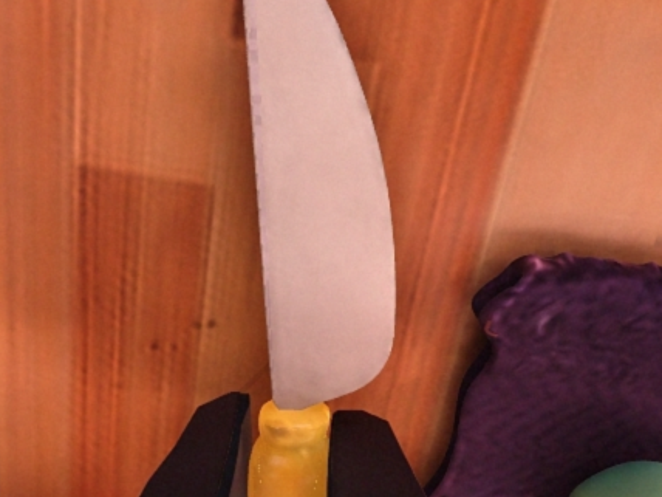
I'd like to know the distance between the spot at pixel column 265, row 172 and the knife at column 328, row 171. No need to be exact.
Estimated: 1 centimeter.
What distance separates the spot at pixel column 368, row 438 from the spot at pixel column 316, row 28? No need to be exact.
About 7 centimeters, straight-line.
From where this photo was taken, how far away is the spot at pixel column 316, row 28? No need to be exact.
Close to 10 centimeters.
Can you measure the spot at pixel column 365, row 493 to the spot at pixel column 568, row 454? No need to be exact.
Just about 7 centimeters.
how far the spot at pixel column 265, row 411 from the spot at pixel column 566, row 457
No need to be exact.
Close to 8 centimeters.
